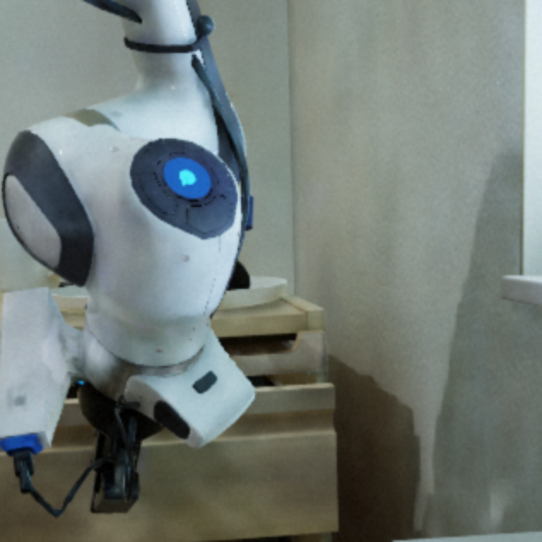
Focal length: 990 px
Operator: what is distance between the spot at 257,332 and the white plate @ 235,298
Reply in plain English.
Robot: My estimate is 2.4in.
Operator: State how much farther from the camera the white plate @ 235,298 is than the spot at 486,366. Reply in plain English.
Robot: The gap is 6.7in.
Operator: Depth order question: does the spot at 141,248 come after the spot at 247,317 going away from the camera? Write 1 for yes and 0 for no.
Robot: 0
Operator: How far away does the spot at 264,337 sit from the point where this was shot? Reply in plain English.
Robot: The depth is 37.5in.
